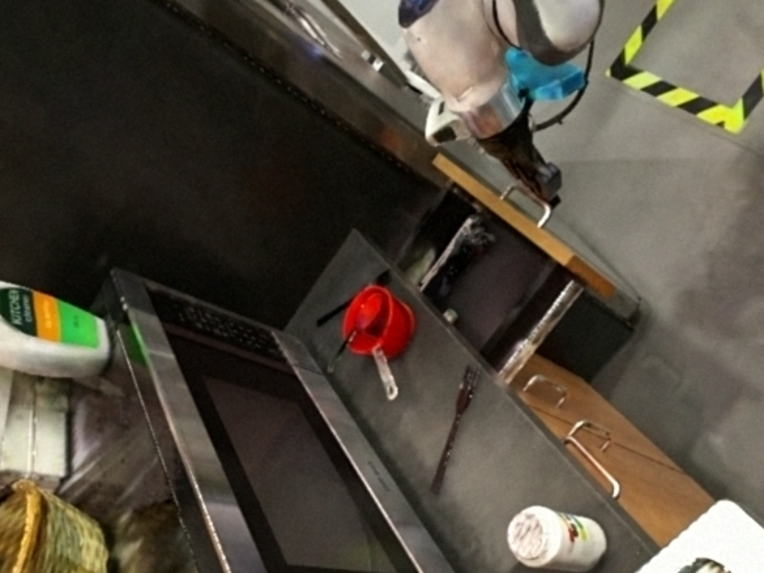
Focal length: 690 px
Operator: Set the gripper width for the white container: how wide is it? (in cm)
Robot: Roughly 5.2 centimeters.
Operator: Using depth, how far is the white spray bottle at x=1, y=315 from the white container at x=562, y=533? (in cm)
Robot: Roughly 59.3 centimeters.
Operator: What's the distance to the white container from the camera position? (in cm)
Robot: Roughly 59.8 centimeters.
